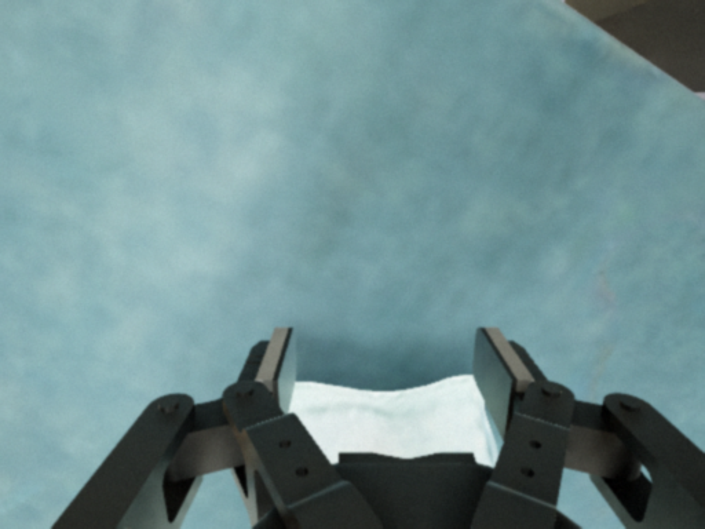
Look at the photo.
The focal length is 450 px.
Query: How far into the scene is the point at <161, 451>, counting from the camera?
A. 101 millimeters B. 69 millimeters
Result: A.
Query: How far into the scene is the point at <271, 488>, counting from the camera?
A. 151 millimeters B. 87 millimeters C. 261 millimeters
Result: B.
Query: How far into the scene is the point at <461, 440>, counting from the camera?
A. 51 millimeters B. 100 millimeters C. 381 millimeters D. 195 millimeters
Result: D.
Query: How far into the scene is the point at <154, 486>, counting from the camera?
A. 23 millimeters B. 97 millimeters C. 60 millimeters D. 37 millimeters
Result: B.
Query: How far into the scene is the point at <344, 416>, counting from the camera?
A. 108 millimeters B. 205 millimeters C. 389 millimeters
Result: B.
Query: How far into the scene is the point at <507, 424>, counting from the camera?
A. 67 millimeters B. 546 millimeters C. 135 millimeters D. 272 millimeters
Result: C.
